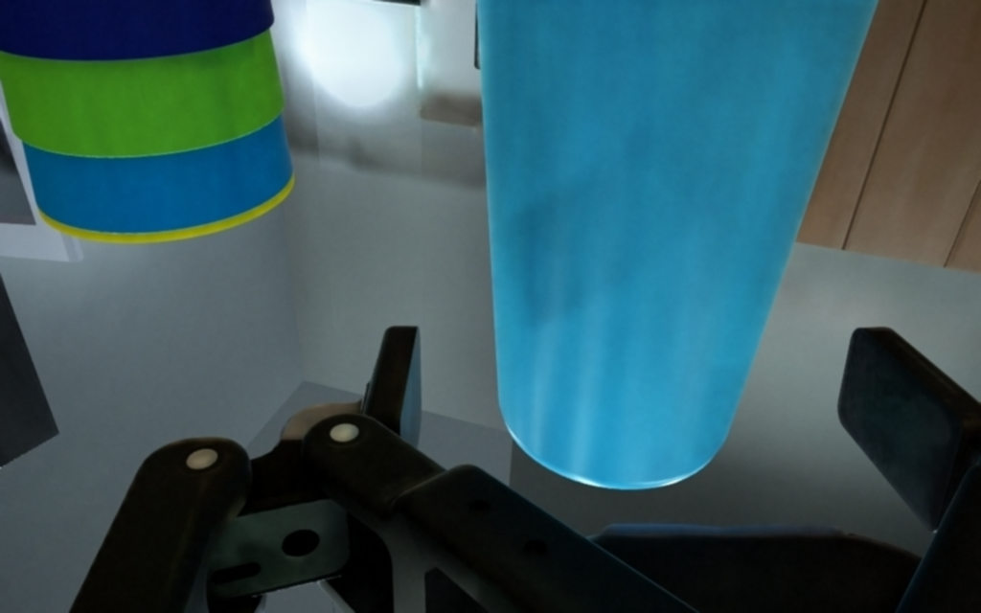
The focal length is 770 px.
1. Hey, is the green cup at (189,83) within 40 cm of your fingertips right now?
yes
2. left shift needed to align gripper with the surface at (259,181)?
yes
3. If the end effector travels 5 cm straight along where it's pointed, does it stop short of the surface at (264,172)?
yes
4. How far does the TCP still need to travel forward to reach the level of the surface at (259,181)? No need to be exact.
11 cm
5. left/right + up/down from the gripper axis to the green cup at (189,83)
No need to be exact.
12 cm to the left; 4 cm up
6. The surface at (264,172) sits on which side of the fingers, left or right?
left
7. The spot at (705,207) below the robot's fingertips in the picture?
no
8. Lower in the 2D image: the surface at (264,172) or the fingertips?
the fingertips
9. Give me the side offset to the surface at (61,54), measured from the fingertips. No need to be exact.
15 cm to the left
